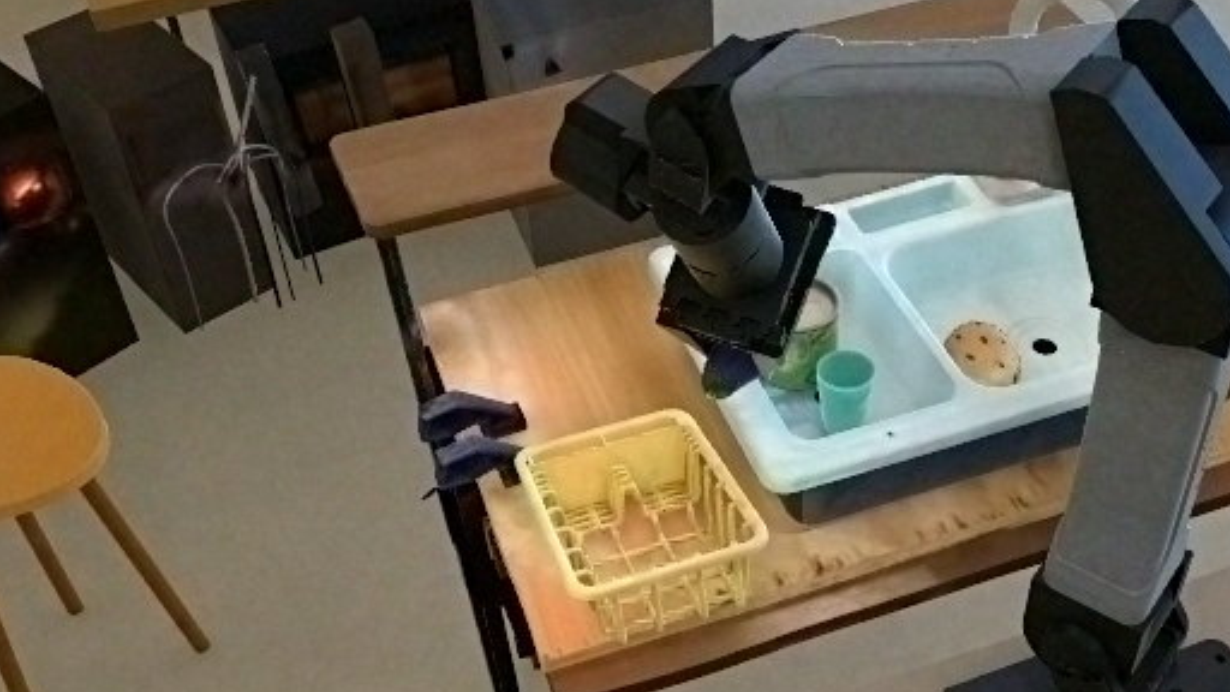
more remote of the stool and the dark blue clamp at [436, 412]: The stool
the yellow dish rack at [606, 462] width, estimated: 13.2 cm
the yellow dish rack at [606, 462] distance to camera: 108.1 cm
